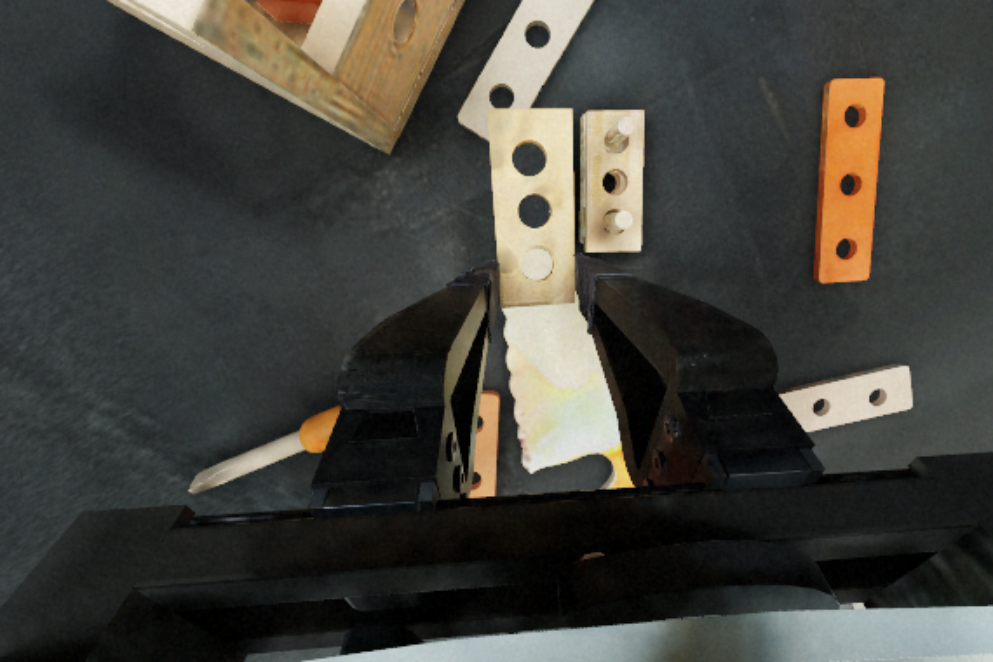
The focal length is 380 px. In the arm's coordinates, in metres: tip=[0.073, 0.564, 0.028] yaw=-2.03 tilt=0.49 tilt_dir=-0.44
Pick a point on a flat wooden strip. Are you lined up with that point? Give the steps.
Flat wooden strip: pixel (516, 61)
Spot straight below the gripper: (528, 251)
Gap right in the picture ≈ -0.004 m
Gap up in the picture ≈ 0.096 m
Picture right, in the arm's axes = (cos(yaw), sin(yaw)) = (cos(-2.03), sin(-2.03)) = (-0.443, -0.896)
Picture up, in the arm's axes = (-sin(yaw), cos(yaw)) = (0.896, -0.443)
Move = gap right × picture right + gap up × picture up = -0.004 × (-0.443, -0.896) + 0.096 × (0.896, -0.443) = (0.088, -0.039) m
Goal = tip + move = (0.073, 0.564) + (0.088, -0.039) = (0.161, 0.525) m
Length of the move = √(0.088² + (-0.039)²) = 0.096 m
Lined up (within 0.02 m)? 0.096 ≥ 0.02, so no
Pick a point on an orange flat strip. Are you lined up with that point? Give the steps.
Orange flat strip: pixel (837, 220)
Spot straight below the gripper: (528, 251)
Gap right in the picture ≈ 0.174 m
Gap up in the picture ≈ 0.014 m
Picture right, in the arm's axes = (cos(yaw), sin(yaw)) = (cos(-2.03), sin(-2.03)) = (-0.443, -0.896)
Picture up, in the arm's axes = (-sin(yaw), cos(yaw)) = (0.896, -0.443)
Move = gap right × picture right + gap up × picture up = 0.174 × (-0.443, -0.896) + 0.014 × (0.896, -0.443) = (-0.065, -0.162) m
Goal = tip + move = (0.073, 0.564) + (-0.065, -0.162) = (0.008, 0.402) m
Length of the move = √((-0.065)² + (-0.162)²) = 0.175 m
Lined up (within 0.02 m)? 0.175 ≥ 0.02, so no
